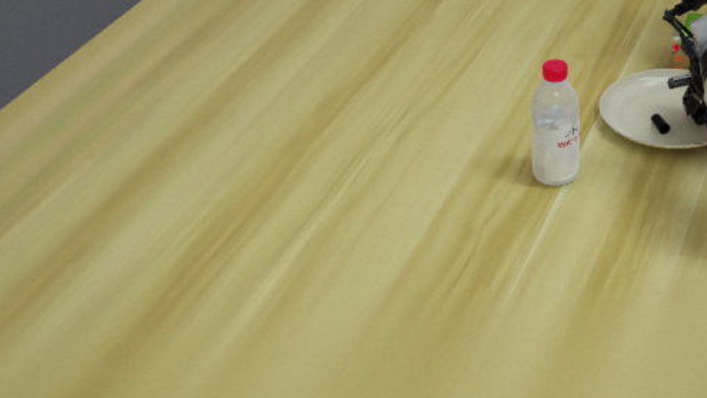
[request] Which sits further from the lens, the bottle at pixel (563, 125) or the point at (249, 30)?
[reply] the point at (249, 30)
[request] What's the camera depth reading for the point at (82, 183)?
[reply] approx. 1.50 metres
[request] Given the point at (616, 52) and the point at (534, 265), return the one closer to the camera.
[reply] the point at (534, 265)
